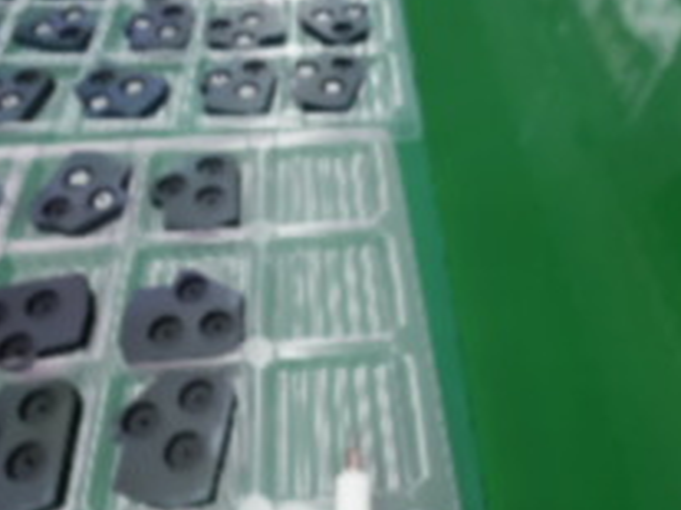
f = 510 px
| the spot at pixel (511, 248) depth | 23.3 cm |
| larger camera distance the black block at pixel (340, 31) or the spot at pixel (1, 501) | The black block at pixel (340, 31) |
| the spot at pixel (491, 37) range from camera | 33.0 cm |
| depth at the spot at pixel (521, 208) | 24.7 cm |
| the spot at pixel (41, 386) → the black block at pixel (340, 31) length | 25.2 cm |
| lens-to-spot at pixel (41, 386) distance | 18.5 cm |
| the spot at pixel (544, 228) distance to camera | 24.0 cm |
| estimated depth of the spot at pixel (583, 143) | 27.3 cm |
